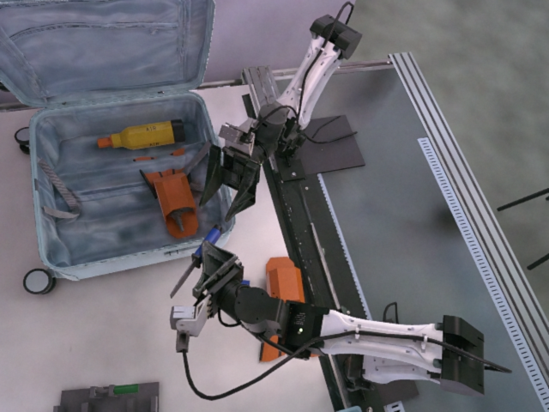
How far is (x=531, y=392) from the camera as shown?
104.6 centimetres

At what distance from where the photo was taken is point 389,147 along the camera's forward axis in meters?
1.30

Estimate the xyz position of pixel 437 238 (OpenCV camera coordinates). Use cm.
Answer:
(45.7, 9.0, 118.9)

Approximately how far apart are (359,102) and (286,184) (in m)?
0.40

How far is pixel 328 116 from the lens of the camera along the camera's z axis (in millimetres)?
1309

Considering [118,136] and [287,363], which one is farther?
[118,136]

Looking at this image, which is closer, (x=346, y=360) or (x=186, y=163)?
(x=346, y=360)

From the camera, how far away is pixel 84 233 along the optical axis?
3.325 feet

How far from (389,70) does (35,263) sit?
1.20 meters

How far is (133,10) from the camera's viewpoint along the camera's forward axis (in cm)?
77.0

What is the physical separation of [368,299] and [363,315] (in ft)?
0.16

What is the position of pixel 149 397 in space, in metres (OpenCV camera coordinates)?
(-0.265, 0.407, 0.902)

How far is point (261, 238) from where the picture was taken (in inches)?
43.46

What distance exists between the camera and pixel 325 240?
1122mm

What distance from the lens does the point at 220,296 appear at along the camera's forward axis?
0.73 metres

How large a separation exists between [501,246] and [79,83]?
1195 millimetres

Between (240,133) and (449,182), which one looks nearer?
(240,133)
